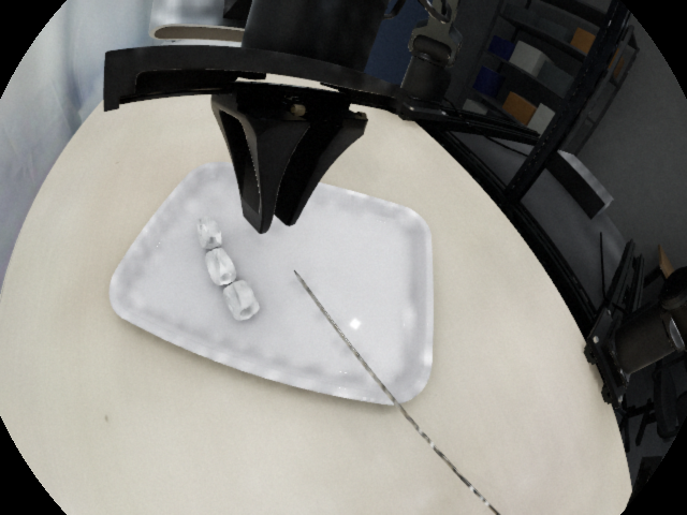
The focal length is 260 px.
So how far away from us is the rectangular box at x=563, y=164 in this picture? approximately 21.4 inches
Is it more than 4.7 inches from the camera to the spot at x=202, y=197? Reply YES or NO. YES
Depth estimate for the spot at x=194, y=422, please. approximately 5.3 inches
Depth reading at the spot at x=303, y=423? approximately 6.1 inches
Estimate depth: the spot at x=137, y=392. approximately 5.3 inches
